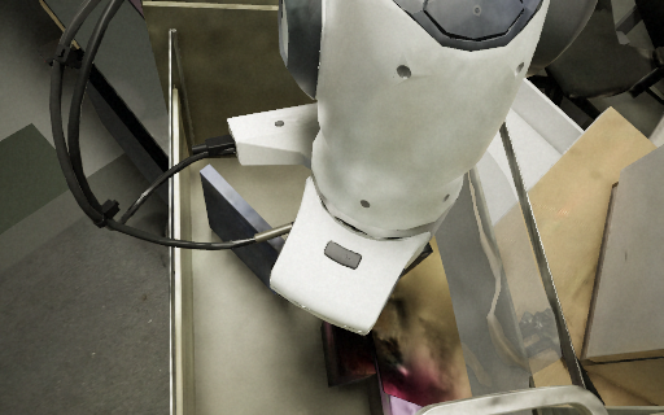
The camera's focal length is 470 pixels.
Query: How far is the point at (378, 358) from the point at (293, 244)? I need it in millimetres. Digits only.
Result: 267
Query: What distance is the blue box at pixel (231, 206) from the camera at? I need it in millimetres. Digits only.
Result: 466
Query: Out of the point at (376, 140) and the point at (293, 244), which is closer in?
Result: point at (376, 140)
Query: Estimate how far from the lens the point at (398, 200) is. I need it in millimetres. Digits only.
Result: 233
